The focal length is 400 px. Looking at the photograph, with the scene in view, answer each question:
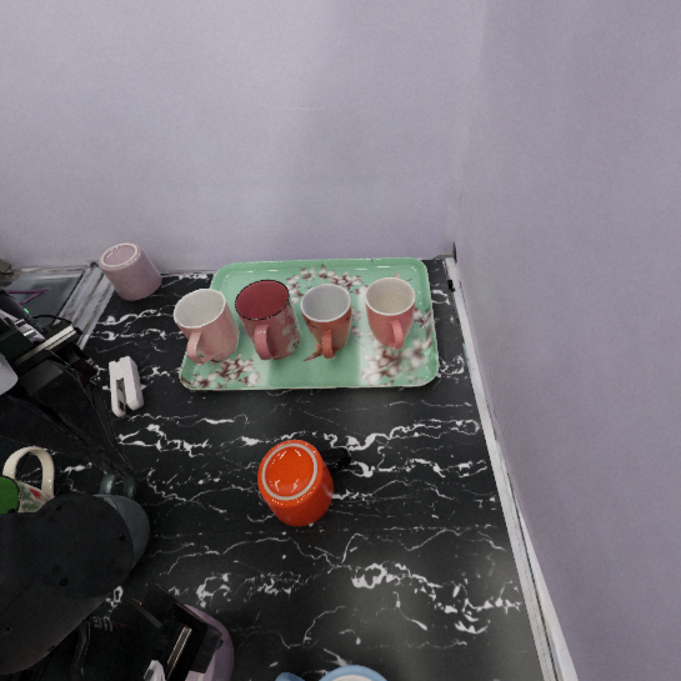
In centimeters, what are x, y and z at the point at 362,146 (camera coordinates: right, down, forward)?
(4.4, -35.2, 69.4)

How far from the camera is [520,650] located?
459mm

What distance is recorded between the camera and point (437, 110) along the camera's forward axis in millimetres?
632

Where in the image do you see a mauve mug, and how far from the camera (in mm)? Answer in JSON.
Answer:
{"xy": [138, 269], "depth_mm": 804}

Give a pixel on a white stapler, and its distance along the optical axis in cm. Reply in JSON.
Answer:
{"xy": [123, 381], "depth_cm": 70.7}

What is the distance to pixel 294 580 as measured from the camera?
20.74 inches

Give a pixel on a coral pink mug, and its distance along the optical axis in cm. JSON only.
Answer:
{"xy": [397, 310], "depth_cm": 71.0}

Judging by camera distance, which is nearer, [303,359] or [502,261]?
[502,261]

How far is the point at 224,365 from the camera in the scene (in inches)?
28.50

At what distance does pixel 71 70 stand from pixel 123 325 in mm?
433

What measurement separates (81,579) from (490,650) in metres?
0.446

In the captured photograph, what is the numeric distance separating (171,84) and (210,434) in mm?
562

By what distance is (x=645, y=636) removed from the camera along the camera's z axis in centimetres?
30.3

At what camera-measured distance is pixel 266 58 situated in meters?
0.596

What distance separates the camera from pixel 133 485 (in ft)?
1.926

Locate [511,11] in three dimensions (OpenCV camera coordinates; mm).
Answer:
(200, -383, 422)

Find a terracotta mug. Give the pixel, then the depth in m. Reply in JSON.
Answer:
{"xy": [324, 321], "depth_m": 0.622}

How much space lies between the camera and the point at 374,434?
2.039ft

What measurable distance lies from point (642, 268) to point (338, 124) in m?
0.569

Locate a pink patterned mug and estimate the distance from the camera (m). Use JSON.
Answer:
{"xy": [258, 306], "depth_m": 0.709}

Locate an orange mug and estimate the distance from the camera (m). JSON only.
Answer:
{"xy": [293, 500], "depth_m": 0.496}

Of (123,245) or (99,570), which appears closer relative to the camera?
(99,570)

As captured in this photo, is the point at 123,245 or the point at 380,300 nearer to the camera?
the point at 380,300
